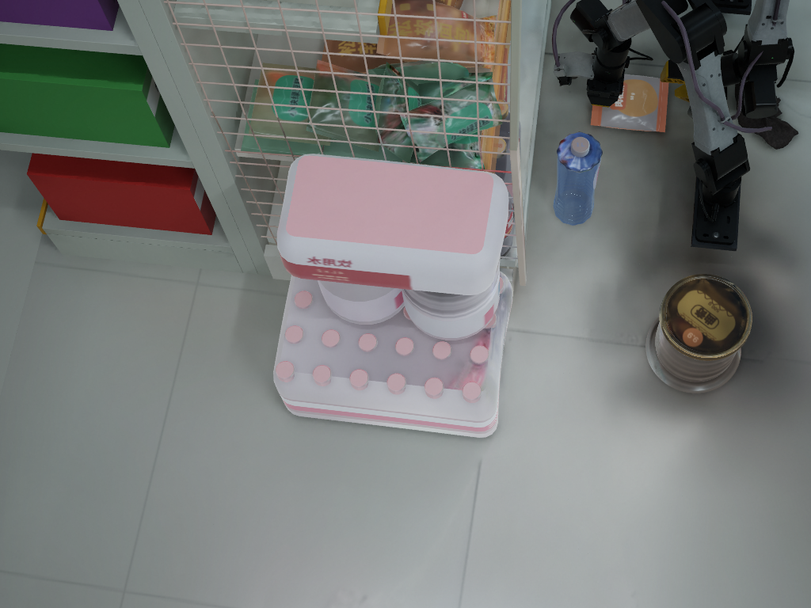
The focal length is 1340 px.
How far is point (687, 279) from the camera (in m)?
2.327
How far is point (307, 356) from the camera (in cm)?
228.3
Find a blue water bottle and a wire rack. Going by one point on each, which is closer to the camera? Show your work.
Blue water bottle: pixel (570, 188), depth ≈ 242.4 cm
Wire rack: pixel (458, 40), depth ≈ 172.5 cm
Depths: 172.5 < 242.4
Answer: wire rack
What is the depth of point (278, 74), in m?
2.108
